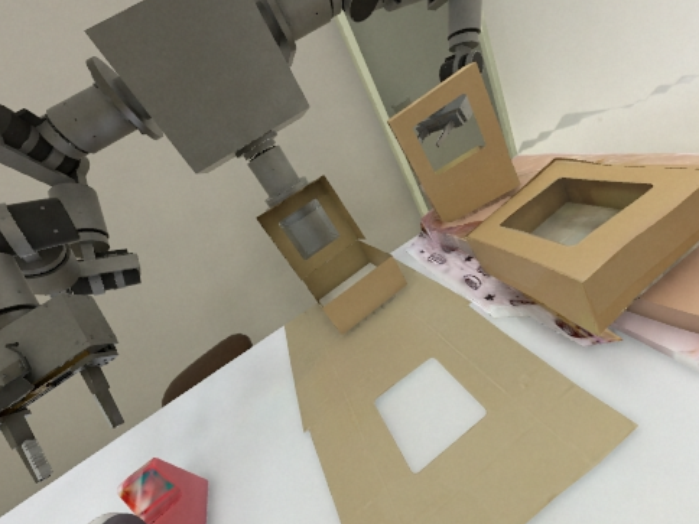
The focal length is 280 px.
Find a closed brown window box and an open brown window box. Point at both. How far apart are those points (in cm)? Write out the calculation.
Closed brown window box: at (595, 237), depth ≈ 25.6 cm
Open brown window box: at (317, 236), depth ≈ 61.4 cm
Difference across the image ≈ 30.8 cm
Depth difference = 61.4 − 25.6 = 35.8 cm
Distance = √(difference across the image² + depth difference²) = √(30.8² + 35.8²) = 47.2 cm
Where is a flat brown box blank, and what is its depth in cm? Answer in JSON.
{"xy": [405, 456], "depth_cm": 29.2}
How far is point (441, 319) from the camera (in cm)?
41.8
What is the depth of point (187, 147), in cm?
63.1
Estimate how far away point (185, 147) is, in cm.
63.0
